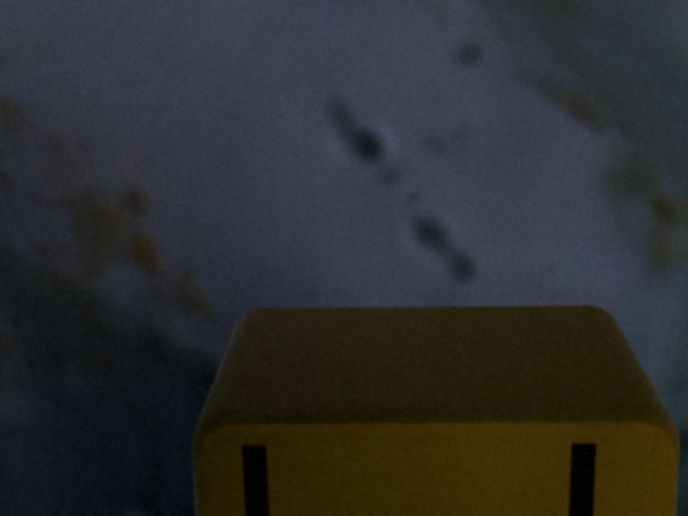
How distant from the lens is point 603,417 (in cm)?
6.8

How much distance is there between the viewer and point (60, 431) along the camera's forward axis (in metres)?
0.152

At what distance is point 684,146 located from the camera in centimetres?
13.9

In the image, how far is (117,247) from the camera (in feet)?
0.475

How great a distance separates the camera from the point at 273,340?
0.081 meters

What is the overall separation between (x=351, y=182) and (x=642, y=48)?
0.038m

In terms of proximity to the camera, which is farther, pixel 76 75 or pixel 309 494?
pixel 76 75

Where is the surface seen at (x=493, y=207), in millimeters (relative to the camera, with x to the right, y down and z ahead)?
(18, -6, 142)

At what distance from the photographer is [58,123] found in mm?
140

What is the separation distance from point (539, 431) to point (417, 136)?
7.6 centimetres

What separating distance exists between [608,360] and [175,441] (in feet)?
0.288

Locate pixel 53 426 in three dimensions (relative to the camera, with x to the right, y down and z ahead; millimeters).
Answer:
(-38, 22, 152)

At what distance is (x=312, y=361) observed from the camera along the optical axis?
0.251 ft

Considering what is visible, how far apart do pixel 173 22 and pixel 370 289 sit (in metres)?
0.040

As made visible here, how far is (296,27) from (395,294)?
0.114 ft

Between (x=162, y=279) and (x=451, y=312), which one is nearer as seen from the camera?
(x=451, y=312)

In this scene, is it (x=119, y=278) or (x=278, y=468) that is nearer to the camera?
(x=278, y=468)

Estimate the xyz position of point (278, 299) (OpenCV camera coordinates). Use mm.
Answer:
(-8, 5, 146)

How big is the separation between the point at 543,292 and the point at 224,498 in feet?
0.272

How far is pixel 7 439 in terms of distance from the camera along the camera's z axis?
15.3 cm

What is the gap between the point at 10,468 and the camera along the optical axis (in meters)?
0.154
